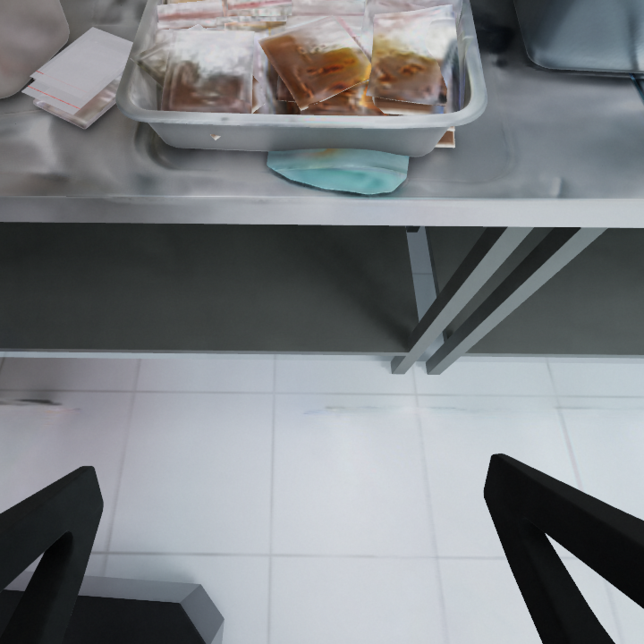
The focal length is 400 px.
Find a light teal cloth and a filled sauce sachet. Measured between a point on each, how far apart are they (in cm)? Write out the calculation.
Light teal cloth: at (367, 165), depth ≈ 37.2 cm
Filled sauce sachet: at (408, 78), depth ≈ 34.0 cm
Gap in the image plane ≈ 6.6 cm
Depth gap = 37.2 - 34.0 = 3.2 cm
Total distance = √(gap in the image plane² + depth gap²) = √(6.6² + 3.2²) = 7.3 cm
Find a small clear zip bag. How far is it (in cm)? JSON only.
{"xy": [88, 68], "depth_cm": 42.9}
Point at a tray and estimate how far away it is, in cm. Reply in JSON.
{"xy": [404, 139], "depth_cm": 36.2}
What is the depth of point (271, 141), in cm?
37.4
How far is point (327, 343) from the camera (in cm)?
102.6
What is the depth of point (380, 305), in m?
1.07
